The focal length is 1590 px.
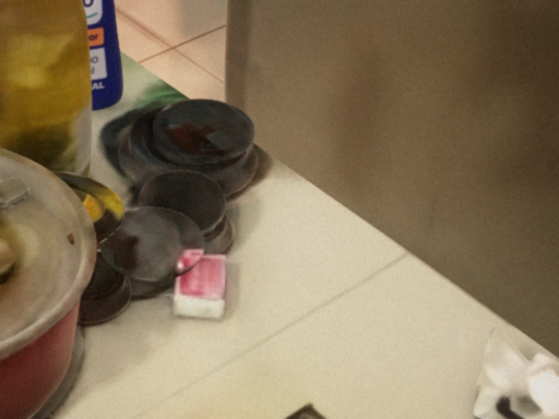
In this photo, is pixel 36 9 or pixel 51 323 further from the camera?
pixel 36 9

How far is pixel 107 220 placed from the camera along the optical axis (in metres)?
1.052

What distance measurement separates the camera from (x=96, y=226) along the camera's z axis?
3.435 feet

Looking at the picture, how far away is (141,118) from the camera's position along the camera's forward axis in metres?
1.253

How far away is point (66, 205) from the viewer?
104.3 cm

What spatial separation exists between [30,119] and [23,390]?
21.4 cm

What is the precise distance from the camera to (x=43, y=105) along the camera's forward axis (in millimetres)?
1095

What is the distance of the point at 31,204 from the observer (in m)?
1.069

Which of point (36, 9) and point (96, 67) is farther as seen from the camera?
point (96, 67)

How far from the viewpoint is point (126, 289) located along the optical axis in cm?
111.4

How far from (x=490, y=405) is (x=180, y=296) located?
22.4cm

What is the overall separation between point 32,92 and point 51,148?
5.2cm

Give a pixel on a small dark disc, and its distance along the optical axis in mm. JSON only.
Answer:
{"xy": [143, 237], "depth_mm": 1133}

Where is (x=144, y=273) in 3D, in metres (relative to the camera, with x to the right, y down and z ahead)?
(-0.094, 0.044, 1.108)

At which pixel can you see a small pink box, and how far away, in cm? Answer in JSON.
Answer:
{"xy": [193, 292], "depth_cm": 110.4}

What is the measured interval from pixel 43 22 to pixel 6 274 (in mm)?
174

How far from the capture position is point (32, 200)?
107.2cm

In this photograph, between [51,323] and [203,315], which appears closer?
[51,323]

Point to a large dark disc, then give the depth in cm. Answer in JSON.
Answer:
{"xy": [213, 118], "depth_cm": 125.0}

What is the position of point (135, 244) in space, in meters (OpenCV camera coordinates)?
(-0.101, 0.025, 1.126)
